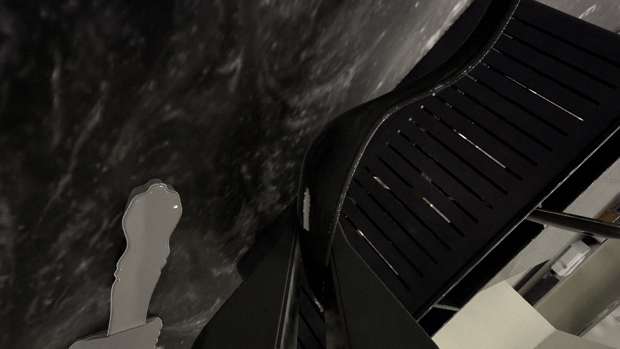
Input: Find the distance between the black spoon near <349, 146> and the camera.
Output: 115 millimeters.
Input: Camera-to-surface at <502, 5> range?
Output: 113 millimeters.
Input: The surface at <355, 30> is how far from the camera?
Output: 208 millimeters.
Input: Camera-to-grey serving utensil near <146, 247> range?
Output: 205 millimeters.
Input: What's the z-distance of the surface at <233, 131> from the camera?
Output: 205 millimeters.
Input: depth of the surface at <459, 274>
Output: 202 millimeters.
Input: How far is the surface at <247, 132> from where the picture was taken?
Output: 211 millimeters.
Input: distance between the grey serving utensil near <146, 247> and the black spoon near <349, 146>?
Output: 138 millimeters.
